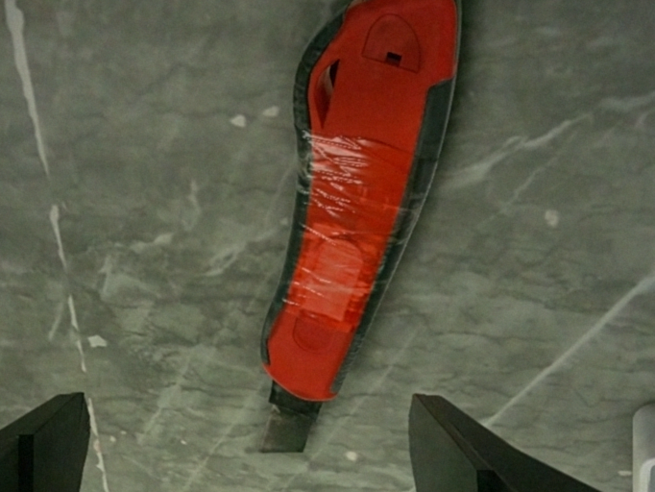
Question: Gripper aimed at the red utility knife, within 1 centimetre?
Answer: nope

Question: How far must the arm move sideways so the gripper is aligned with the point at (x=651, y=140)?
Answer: For the fingers to line up with the point at (x=651, y=140), the hand should shift 10.0 centimetres right.

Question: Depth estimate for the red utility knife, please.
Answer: Relative to the camera, the red utility knife sits at a depth of 20.1 centimetres.

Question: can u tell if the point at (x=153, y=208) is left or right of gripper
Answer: In this image, the point at (x=153, y=208) sits on the gripper's left.

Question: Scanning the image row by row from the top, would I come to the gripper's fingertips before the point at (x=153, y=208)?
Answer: Nope.

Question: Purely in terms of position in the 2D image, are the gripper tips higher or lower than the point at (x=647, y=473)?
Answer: The gripper tips are higher in the 2D image.

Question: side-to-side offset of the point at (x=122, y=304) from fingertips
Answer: In the left-right direction, the point at (x=122, y=304) is displaced from the claw by 5.5 centimetres left.

